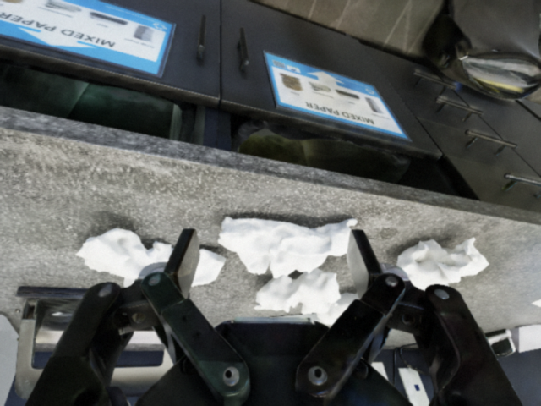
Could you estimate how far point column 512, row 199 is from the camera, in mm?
Point column 512, row 199 sits about 590 mm away.
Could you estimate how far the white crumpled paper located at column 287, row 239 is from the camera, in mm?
The white crumpled paper located at column 287, row 239 sits about 392 mm away.
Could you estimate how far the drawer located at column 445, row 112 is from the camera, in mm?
The drawer located at column 445, row 112 sits about 820 mm away.
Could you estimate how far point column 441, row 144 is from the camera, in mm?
Point column 441, row 144 sits about 660 mm away.
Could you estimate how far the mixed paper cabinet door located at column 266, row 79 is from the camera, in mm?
The mixed paper cabinet door located at column 266, row 79 sits about 587 mm away.
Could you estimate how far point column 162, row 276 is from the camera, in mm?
Point column 162, row 276 sits about 133 mm away.
